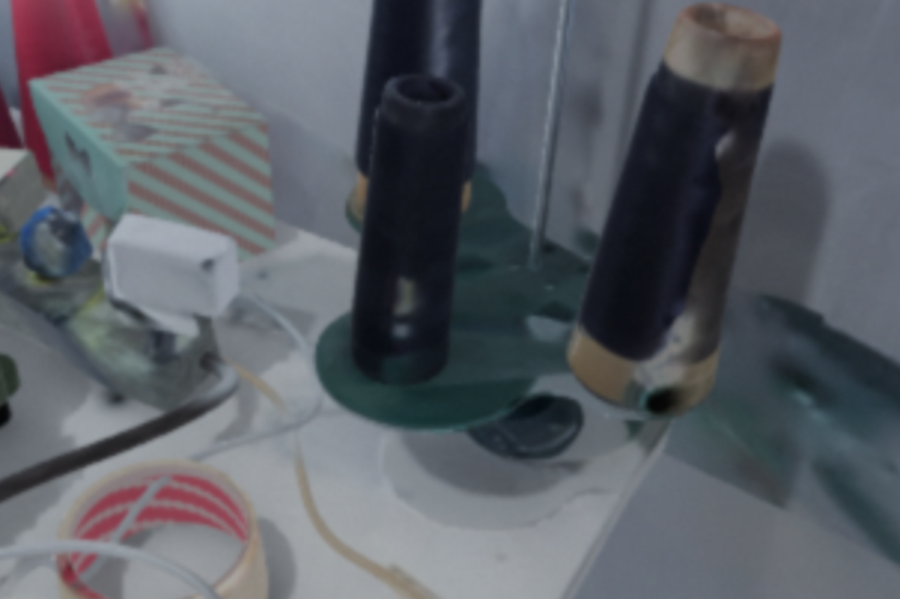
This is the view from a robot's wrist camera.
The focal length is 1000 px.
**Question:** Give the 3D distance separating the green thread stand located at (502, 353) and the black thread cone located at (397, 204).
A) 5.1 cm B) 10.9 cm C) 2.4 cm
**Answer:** B

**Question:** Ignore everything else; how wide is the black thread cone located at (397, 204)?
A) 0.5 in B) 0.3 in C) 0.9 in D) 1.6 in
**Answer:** D

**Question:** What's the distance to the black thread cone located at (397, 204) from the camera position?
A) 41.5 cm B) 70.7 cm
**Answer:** A

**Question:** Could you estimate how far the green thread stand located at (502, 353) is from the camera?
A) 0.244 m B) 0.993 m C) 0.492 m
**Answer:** C

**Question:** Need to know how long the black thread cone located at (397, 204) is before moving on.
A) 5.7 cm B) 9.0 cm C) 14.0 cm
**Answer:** C

